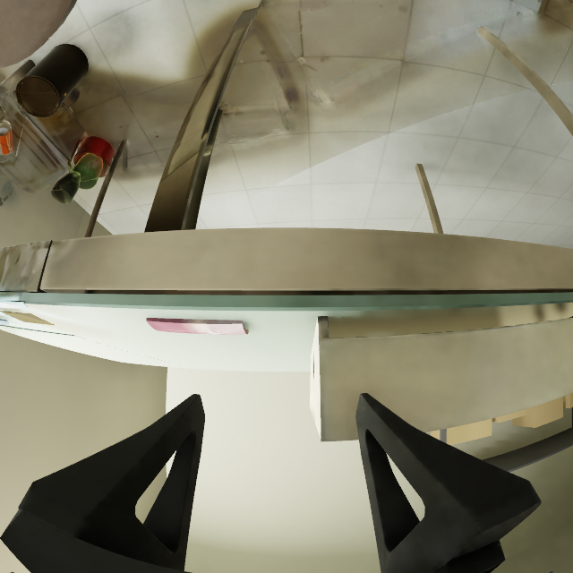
is the dark round canister at [35, 86] closer than 20 centimeters to the camera
(Y/N)

N

What's the camera depth reading for point [394, 110]? (Unit: cm)

81.4 centimeters

distance camera point [329, 372]
(Unit: cm)

14.2 centimeters

What's the distance to point [472, 167] from the camera position? (Unit: cm)

102.3 centimeters

Estimate the distance from the camera to the pink rectangular slab at [198, 324]. (Unit: cm)

16.9 centimeters

what's the real distance the pink rectangular slab at [198, 324] to point [64, 457]
(Unit: cm)

158.5 centimeters

i need the depth for point [235, 107]
(Unit: cm)

82.9 centimeters

